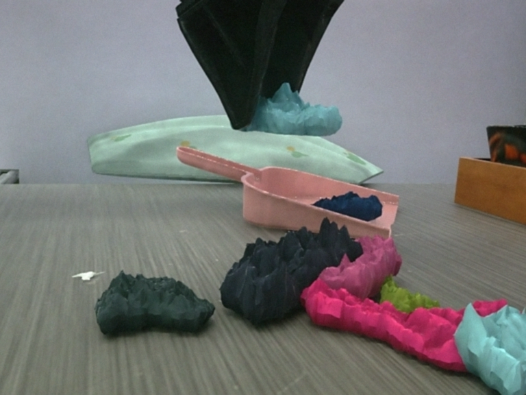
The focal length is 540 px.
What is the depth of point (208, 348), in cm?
22.1
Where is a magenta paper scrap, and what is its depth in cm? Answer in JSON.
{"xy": [377, 320], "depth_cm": 22.8}
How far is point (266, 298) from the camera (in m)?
0.235
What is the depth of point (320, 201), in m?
0.436
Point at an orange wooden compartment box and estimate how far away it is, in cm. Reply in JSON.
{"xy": [518, 186], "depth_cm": 46.9}
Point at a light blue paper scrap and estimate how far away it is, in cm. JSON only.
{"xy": [283, 103], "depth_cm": 35.1}
